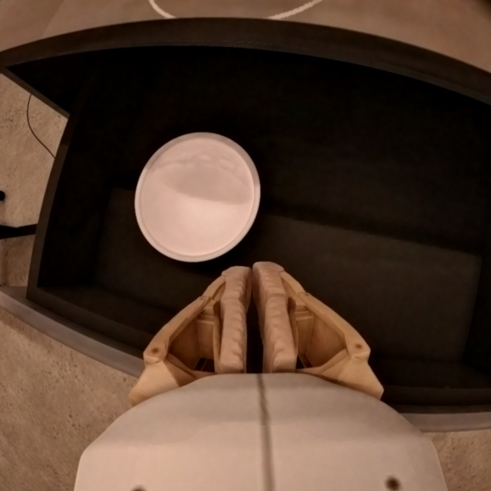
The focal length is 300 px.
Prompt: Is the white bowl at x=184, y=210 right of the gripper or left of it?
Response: I'm going with left.

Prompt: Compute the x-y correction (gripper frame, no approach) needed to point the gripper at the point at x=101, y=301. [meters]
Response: Move 0.157 meters left and 0.084 meters down.

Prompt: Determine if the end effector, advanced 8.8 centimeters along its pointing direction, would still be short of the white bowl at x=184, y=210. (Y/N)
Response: Y.

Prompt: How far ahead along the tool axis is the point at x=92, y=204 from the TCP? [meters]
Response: It's 0.162 meters.

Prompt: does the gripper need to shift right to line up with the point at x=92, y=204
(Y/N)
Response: N.

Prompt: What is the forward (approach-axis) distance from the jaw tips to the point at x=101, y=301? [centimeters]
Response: Estimated 8.4 centimeters.

